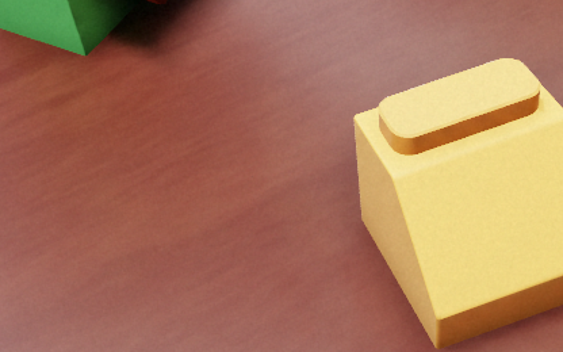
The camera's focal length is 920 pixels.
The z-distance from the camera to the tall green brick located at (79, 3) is 22 centimetres.
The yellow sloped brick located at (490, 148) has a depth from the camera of 16 centimetres.
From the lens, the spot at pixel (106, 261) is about 18 centimetres away.
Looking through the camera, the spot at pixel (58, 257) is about 19 centimetres away.
